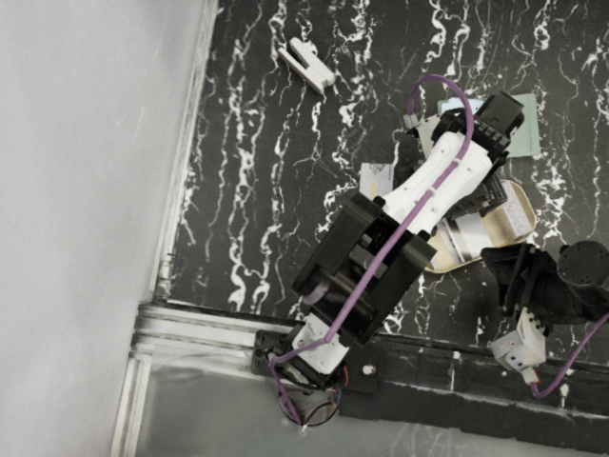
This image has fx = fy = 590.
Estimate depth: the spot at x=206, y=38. 107.9 centimetres
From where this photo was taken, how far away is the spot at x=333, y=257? 54.7 centimetres
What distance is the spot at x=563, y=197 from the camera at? 94.6 centimetres
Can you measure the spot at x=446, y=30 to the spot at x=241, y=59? 35.9 centimetres
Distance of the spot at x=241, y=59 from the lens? 105.1 centimetres
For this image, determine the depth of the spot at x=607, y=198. 93.7 centimetres
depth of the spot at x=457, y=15 101.8 centimetres
